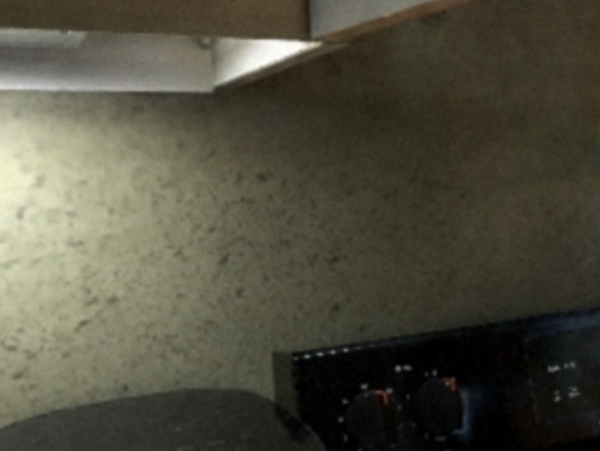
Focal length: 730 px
**distance camera point <273, 154>**
76.8 centimetres

**Is point <407, 229> further back in the scene than point <447, 443>? Return a boolean.**
True

**Which object has the greater depth, point <513, 80> or point <449, 422>?**
Point <513, 80>

**Calculate the distance from point <150, 44> to point <71, 148>.**
11.9 centimetres

**Estimate the true distance between point <273, 154> and point <447, 443>.**
34.0 centimetres

**Guess how far point <150, 44> is from the lens.**
71.9 centimetres

**Depth estimate for point <71, 148>, please.**
70.1 centimetres

